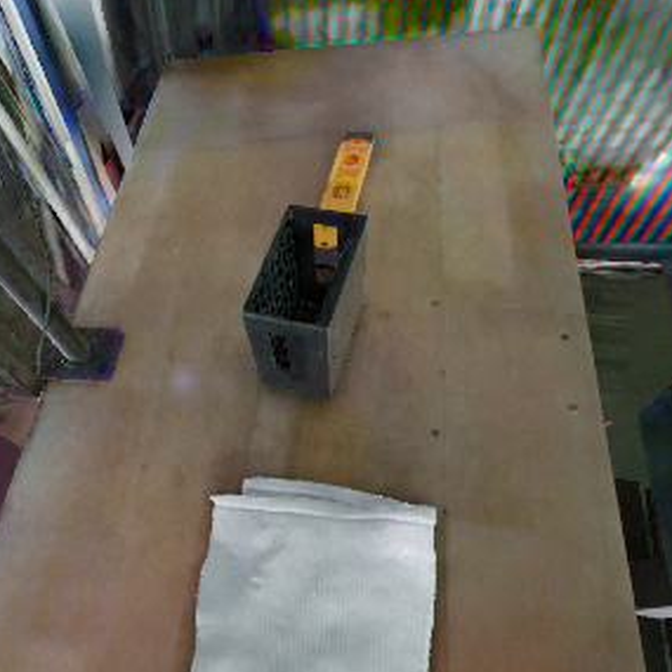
Can you tell me whether point (295, 310) or the white folded cloth at (338, 604) is closer to the camera? Answer in a sentence.
Of point (295, 310) and the white folded cloth at (338, 604), the shallower in depth is the white folded cloth at (338, 604).
Can you tell me whether the black box at (277, 324) or point (307, 277) is closer to the camera? Answer in a sentence.
Of the black box at (277, 324) and point (307, 277), the shallower in depth is the black box at (277, 324).
Can you tell me whether point (265, 366) or point (203, 578) is closer to the camera? Answer in a sentence.
Of point (265, 366) and point (203, 578), the shallower in depth is point (203, 578).
How far is point (267, 581) from where the picture was taken? Answer in a sentence.
The distance from the camera to point (267, 581) comes out to 415 millimeters.
Please tell me the depth of point (281, 564) as seen from the camera. Answer in a sentence.
The depth of point (281, 564) is 423 millimeters.
From the camera, how far is point (288, 611)? Answer in a sentence.
As far as I can tell, point (288, 611) is 403 millimeters from the camera.
